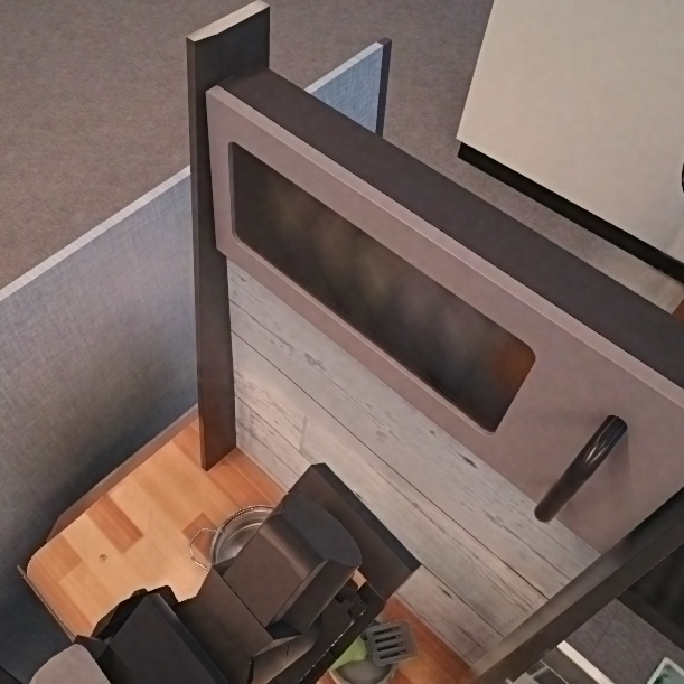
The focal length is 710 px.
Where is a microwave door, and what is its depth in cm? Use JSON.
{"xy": [603, 452], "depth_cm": 31.3}
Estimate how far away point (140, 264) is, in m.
0.77
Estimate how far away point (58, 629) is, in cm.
105.7
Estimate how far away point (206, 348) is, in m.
0.62
